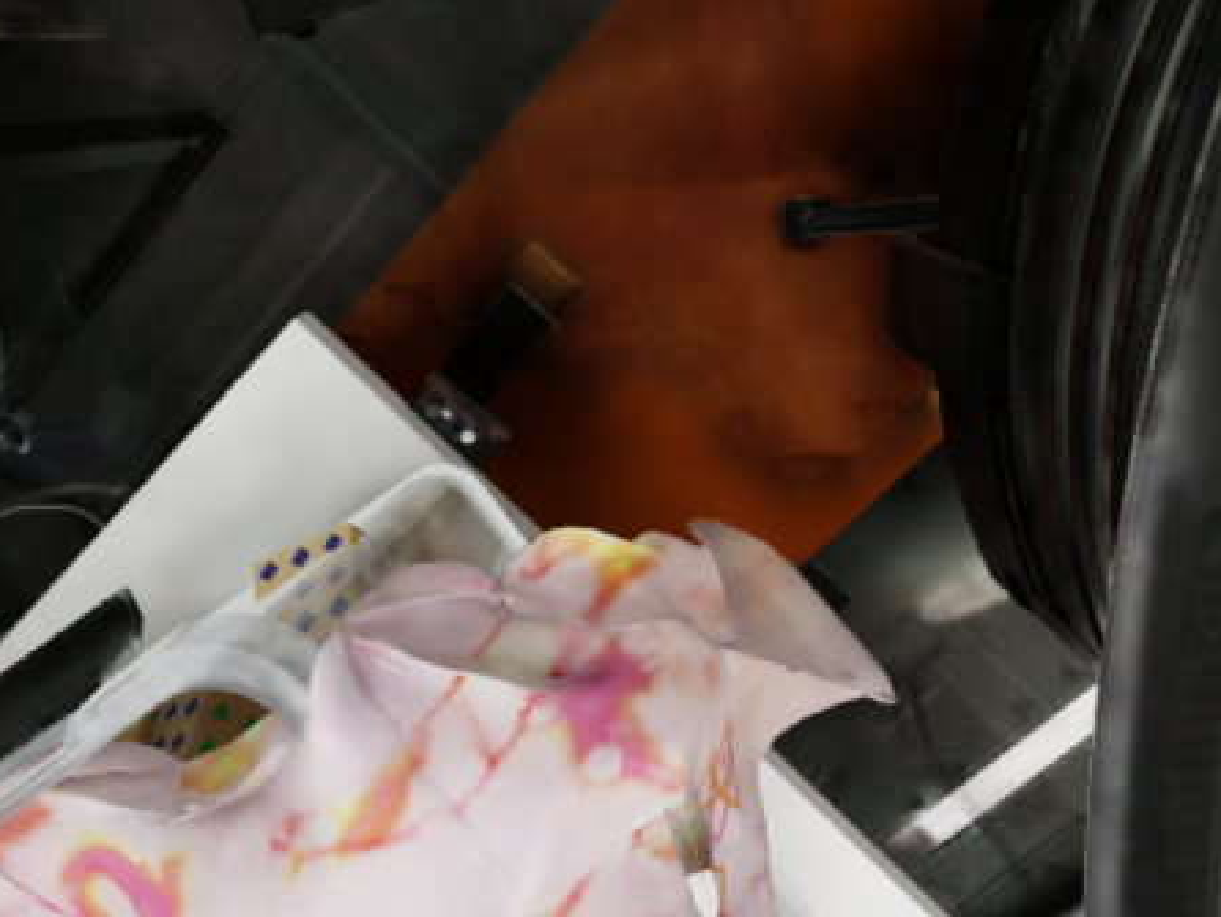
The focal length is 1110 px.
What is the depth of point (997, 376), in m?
0.656
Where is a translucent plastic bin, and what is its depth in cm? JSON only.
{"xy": [47, 704], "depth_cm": 43.4}
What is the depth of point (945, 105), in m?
1.204
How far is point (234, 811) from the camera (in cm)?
40.5
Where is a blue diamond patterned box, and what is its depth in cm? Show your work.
Position in the image: (275, 578)
Endpoints: (254, 584), (352, 525)
Size in the image = sqrt((352 - 254)**2 + (584 - 525)**2) = 114 px
True size ~ 5.4 cm
Distance from the camera = focal length * true size / size in the image = 1110 * 5.4 / 114 = 52.6 cm
